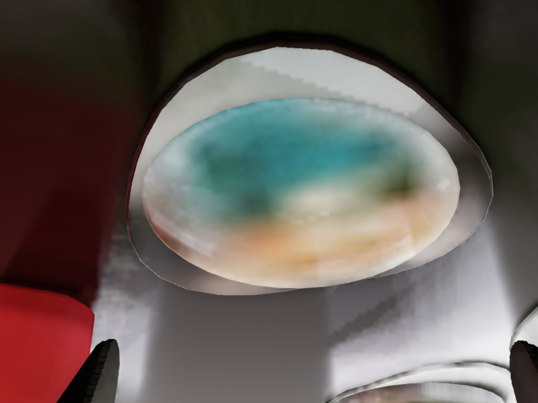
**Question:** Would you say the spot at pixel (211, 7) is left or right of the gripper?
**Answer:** Left

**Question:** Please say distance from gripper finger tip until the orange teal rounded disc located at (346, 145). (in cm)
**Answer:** 3.2 cm

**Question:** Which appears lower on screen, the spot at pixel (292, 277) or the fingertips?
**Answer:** The fingertips

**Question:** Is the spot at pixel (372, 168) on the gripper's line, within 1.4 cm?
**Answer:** No

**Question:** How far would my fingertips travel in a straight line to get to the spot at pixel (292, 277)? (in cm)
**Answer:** 2.6 cm

